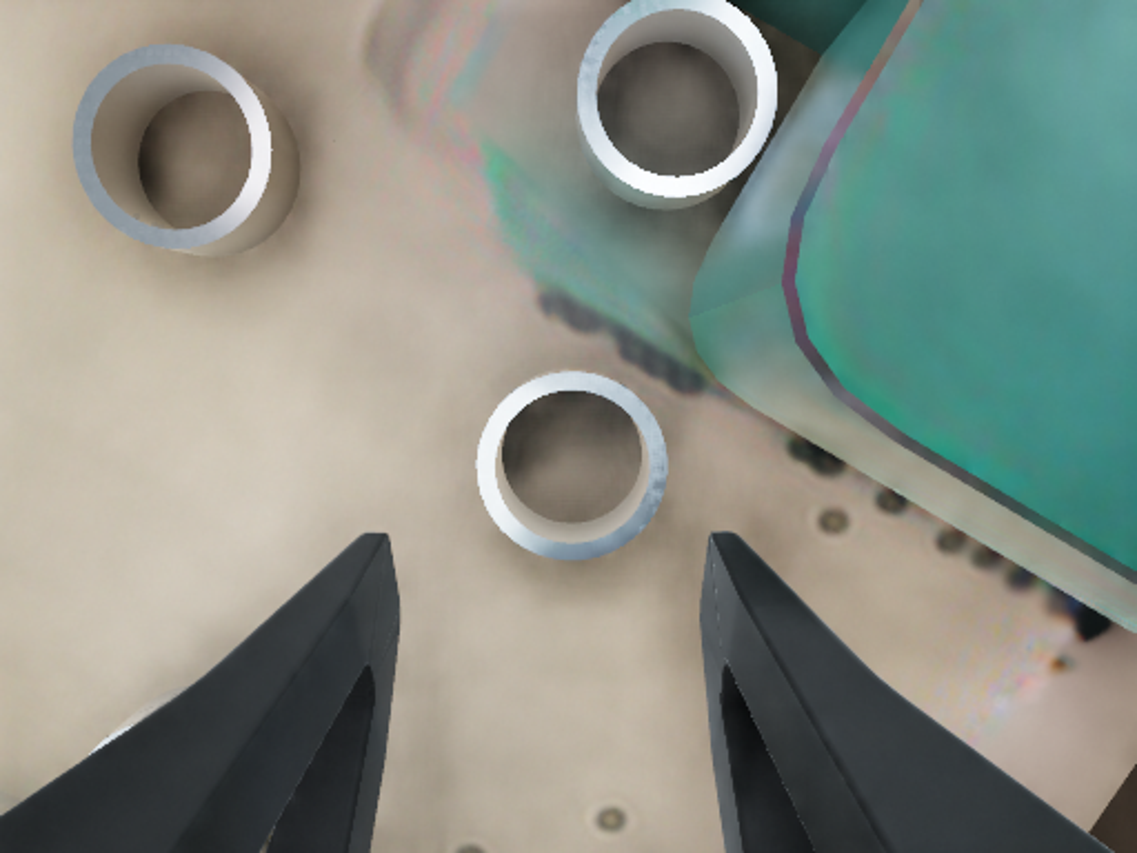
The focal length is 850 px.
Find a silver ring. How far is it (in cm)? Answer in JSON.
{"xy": [589, 538], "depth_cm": 10.7}
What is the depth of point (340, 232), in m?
0.113
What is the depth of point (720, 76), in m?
0.111
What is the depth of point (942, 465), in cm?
6.5
